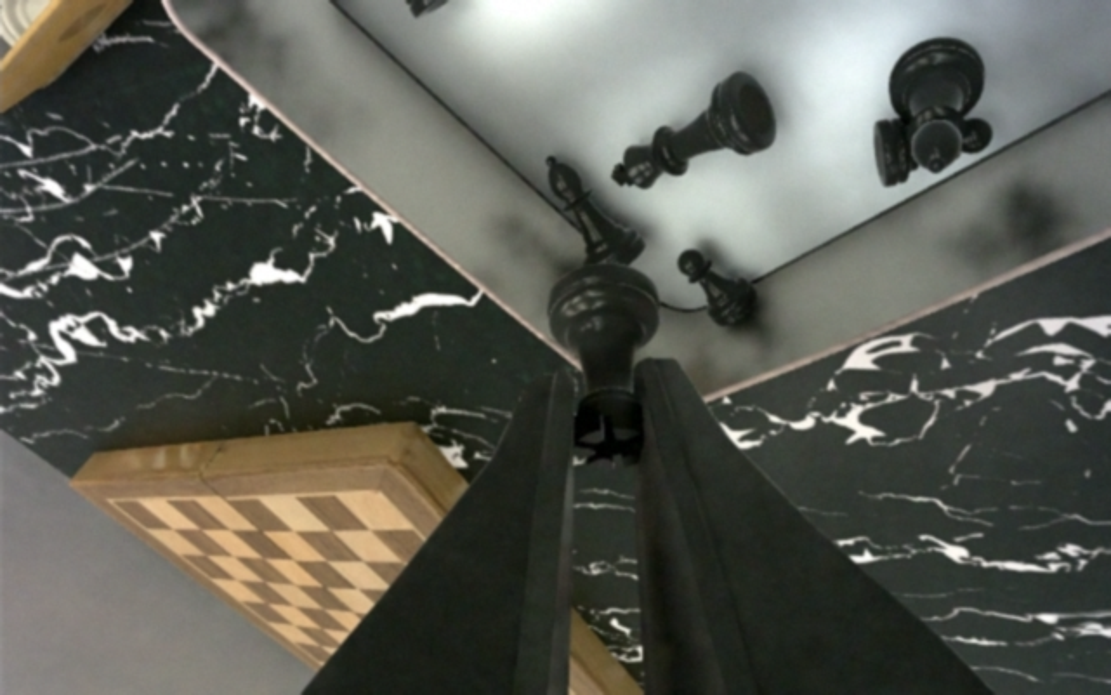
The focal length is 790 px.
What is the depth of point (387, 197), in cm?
20.5
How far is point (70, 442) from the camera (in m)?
0.52
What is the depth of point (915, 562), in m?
0.33
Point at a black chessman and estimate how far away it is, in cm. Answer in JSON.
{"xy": [585, 310], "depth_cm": 11.8}
